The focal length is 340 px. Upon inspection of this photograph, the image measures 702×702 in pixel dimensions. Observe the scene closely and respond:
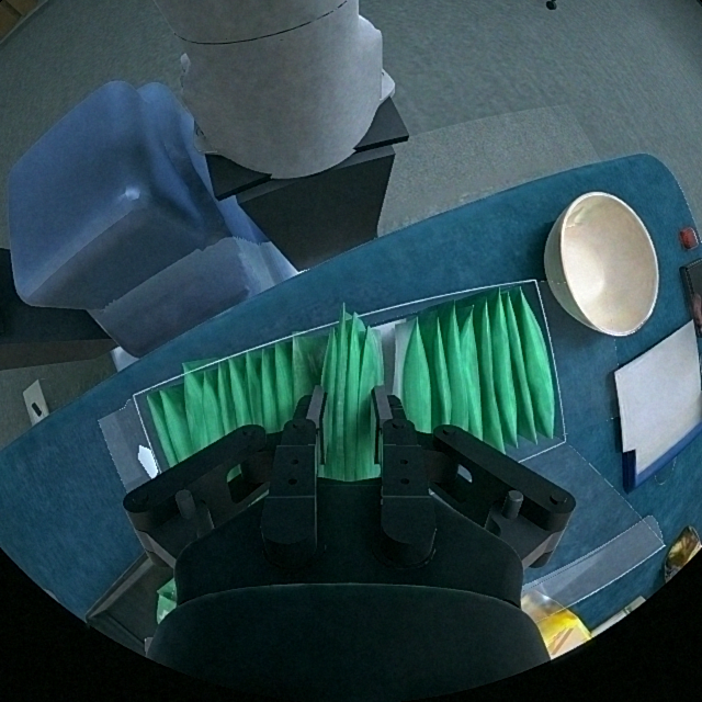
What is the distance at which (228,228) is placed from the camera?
15.50 inches

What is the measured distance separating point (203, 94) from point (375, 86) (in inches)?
5.16

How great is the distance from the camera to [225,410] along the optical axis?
0.178 metres

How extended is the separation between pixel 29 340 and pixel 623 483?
0.751m

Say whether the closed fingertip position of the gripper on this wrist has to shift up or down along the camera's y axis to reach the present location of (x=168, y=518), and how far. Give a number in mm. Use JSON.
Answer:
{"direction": "down", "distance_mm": 20}

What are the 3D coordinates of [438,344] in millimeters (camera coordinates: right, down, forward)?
(46, -3, 174)

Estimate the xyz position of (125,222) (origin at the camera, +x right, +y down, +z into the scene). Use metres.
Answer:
(-0.199, -0.114, 0.241)

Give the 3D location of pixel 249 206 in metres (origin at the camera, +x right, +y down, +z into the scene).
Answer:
(-0.088, -0.126, 0.270)

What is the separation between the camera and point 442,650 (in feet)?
0.086

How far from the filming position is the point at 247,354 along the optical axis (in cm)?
17.5

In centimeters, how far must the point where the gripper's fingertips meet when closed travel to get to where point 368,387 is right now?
1.5

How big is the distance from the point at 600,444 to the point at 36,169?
2.170 ft

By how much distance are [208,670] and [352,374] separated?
5.22 inches

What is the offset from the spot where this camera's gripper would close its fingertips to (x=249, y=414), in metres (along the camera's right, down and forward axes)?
(-0.056, 0.007, 0.019)

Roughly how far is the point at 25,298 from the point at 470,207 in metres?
0.446

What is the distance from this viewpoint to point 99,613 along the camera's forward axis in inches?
10.39

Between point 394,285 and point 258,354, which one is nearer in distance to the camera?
point 258,354

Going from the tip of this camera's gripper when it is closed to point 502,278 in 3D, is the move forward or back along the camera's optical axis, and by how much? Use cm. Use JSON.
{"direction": "forward", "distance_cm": 9.6}

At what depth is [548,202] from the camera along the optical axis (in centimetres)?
25.4

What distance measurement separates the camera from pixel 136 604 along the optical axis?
0.905ft

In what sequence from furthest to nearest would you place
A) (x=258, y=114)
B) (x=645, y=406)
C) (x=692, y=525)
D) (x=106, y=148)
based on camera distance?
1. (x=692, y=525)
2. (x=645, y=406)
3. (x=106, y=148)
4. (x=258, y=114)

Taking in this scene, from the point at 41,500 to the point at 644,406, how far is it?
698mm

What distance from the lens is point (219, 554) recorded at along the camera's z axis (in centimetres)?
6.5

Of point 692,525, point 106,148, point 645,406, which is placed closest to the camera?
point 106,148

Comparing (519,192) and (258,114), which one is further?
(519,192)

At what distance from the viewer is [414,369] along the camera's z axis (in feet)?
0.577

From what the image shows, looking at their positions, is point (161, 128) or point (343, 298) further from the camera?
point (161, 128)
